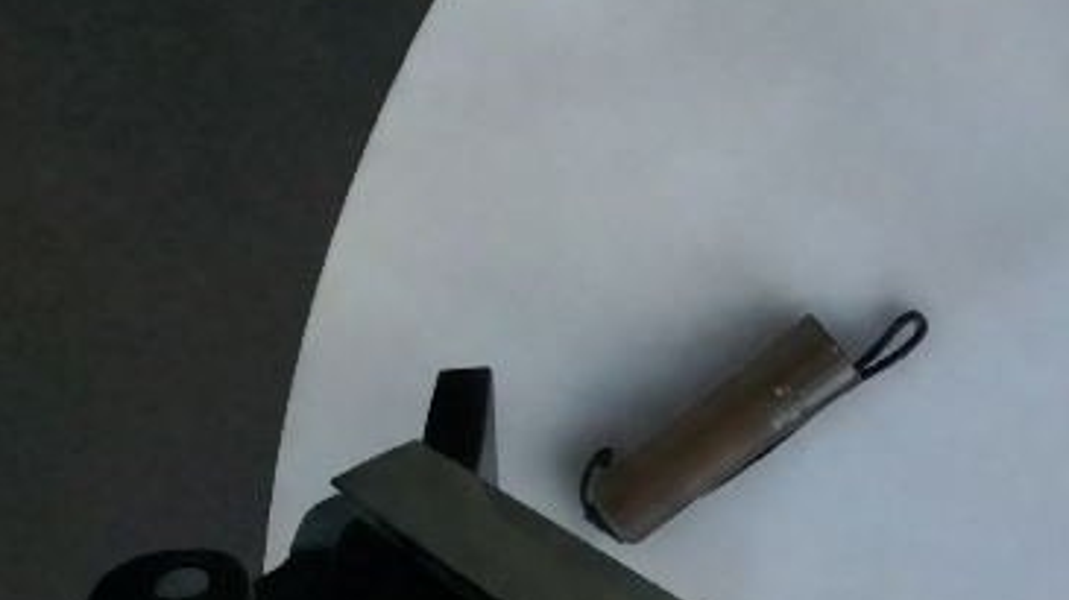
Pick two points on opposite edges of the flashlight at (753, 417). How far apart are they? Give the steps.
Physical span ~ 2.6 cm
Endpoints: (727, 378), (774, 447)
Span in the image = sqrt((774 - 727)**2 + (447 - 378)**2) = 83 px
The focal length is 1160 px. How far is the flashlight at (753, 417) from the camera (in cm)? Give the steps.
Depth = focal length * physical span / span in the image = 1160 * 2.6 / 83 = 36.3 cm
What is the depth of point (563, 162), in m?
0.37
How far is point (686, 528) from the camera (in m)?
0.39
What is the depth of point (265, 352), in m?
1.12
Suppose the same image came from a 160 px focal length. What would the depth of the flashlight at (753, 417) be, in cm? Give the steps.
Depth = focal length * physical span / span in the image = 160 * 2.6 / 83 = 5.0 cm
